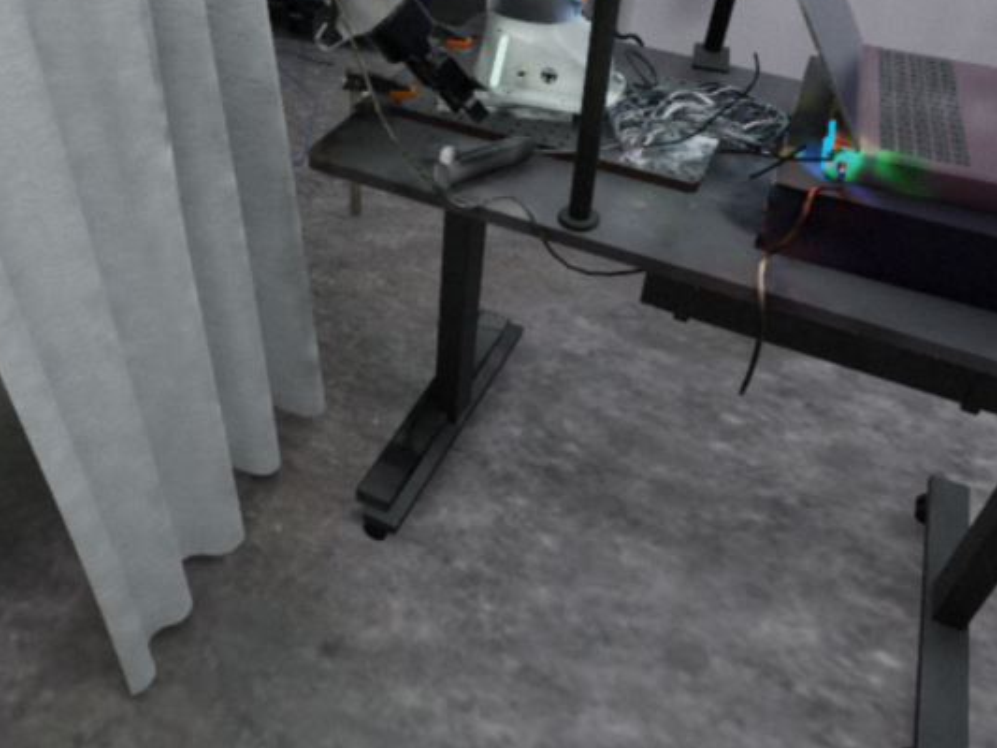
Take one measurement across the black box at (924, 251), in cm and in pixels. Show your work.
True size ≈ 10.3 cm
Endpoints: (914, 291), (938, 202)
Size in pixels = √((938 - 914)² + (291 - 202)²) = 92 px
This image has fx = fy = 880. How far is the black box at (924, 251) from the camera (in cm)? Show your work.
Distance = focal length · true size / size in pixels = 880 · 10.3 / 92 = 98.5 cm
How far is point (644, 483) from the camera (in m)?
1.791
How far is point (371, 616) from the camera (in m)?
1.524
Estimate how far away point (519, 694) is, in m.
1.429
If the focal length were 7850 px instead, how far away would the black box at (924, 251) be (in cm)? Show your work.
Distance = focal length · true size / size in pixels = 7850 · 10.3 / 92 = 878.9 cm
